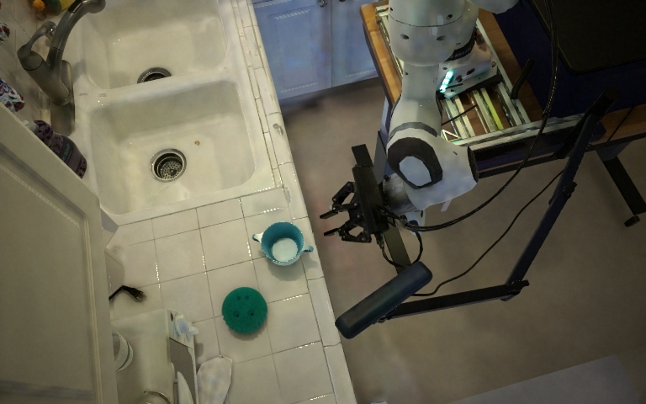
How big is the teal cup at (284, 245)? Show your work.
Actual size: about 10.2 cm
Edges: (269, 225), (295, 260)
Size in pixels = sqrt((295 - 269)^2 + (260 - 225)^2) = 44 px
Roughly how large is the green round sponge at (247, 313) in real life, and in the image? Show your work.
Actual size: about 10.6 cm
Edges: (228, 293), (261, 327)
Size in pixels = sqrt((261 - 228)^2 + (327 - 293)^2) = 47 px
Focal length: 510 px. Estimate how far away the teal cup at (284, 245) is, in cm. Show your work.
Distance = focal length * actual size / size in pixels = 510 * 10.2 / 44 = 118.2 cm
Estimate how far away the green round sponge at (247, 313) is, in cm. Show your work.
Distance = focal length * actual size / size in pixels = 510 * 10.6 / 47 = 115.0 cm
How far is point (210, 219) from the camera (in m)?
1.263
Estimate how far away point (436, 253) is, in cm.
216.2
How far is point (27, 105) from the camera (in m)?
1.313
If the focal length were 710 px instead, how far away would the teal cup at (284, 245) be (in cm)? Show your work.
Distance = focal length * actual size / size in pixels = 710 * 10.2 / 44 = 164.6 cm
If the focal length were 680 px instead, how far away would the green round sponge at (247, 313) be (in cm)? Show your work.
Distance = focal length * actual size / size in pixels = 680 * 10.6 / 47 = 153.4 cm
